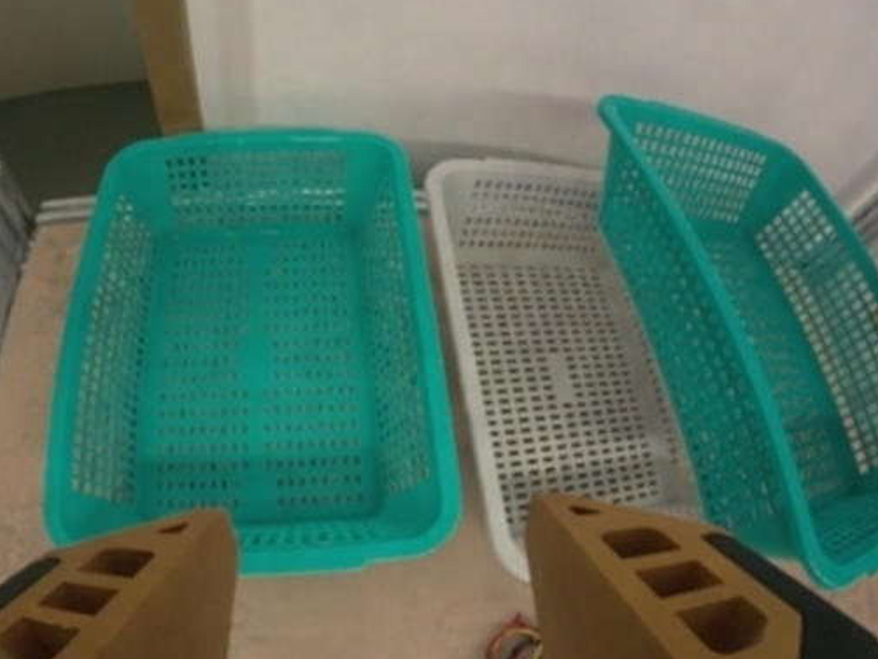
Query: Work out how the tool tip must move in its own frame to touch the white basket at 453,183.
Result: Right 2.6 inches, then up 1.0 inches, then forward 14.6 inches.
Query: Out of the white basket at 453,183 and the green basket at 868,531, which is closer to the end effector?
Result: The green basket.
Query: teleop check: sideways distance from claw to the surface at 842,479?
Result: Right 15.3 inches.
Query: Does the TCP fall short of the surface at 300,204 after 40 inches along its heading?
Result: No.
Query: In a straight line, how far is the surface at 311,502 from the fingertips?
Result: Approx. 11.7 inches.
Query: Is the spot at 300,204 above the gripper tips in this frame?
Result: Yes.
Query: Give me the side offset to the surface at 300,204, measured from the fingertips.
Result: Left 2.9 inches.
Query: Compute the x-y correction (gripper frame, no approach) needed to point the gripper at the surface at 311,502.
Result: Left 2.2 inches, then down 7.7 inches.
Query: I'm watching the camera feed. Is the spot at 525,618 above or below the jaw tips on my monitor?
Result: Below.
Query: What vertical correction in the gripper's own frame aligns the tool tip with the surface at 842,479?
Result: Down 5.6 inches.
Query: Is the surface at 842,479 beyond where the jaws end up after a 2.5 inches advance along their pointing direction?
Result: Yes.
